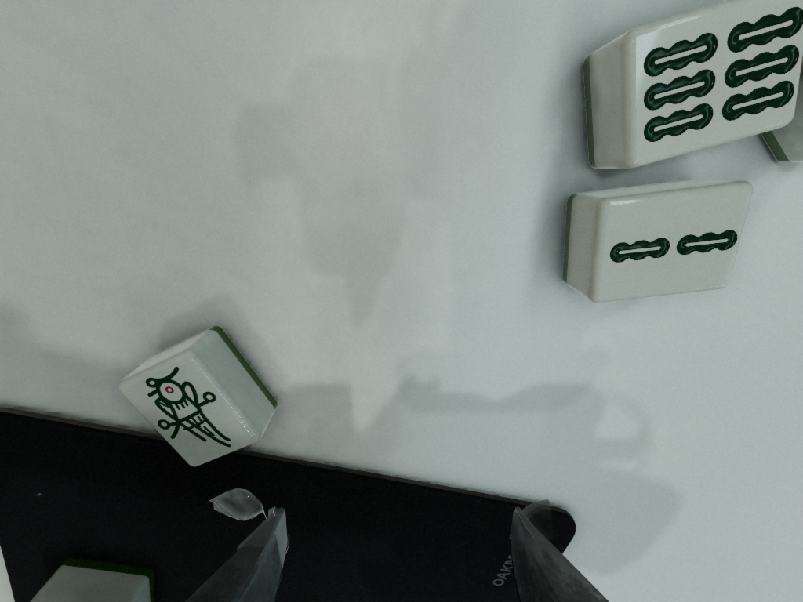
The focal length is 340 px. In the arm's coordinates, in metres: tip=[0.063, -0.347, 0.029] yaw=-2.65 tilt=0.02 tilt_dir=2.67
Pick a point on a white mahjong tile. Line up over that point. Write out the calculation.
White mahjong tile: at (666, 75)
Spot straight below the gripper: (397, 391)
Offset right in the picture ≈ 0.070 m
Offset up in the picture ≈ 0.111 m
Picture right, in the arm's axes = (cos(yaw), sin(yaw)) = (cos(-2.65), sin(-2.65)) = (-0.882, -0.472)
Picture up, in the arm's axes = (-sin(yaw), cos(yaw)) = (0.472, -0.882)
Move = offset right × picture right + offset up × picture up = 0.070 × (-0.882, -0.472) + 0.111 × (0.472, -0.882) = (-0.009, -0.131) m
Target = tip + move = (0.063, -0.347) + (-0.009, -0.131) = (0.054, -0.478) m
Distance to move = √((-0.009)² + (-0.131)²) = 0.131 m
Lined up to begin with (within 0.02 m)? 0.131 ≥ 0.02, so no
